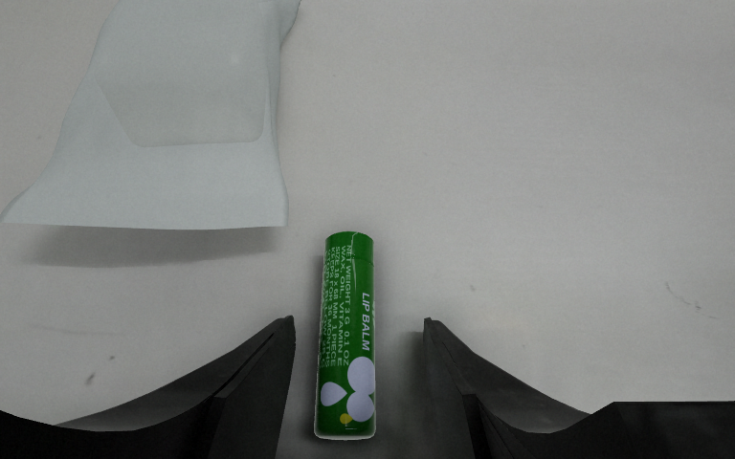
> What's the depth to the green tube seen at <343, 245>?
153mm
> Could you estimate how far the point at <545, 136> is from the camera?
203mm
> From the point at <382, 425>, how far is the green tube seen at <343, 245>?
63mm
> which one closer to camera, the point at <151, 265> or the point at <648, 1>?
the point at <151, 265>
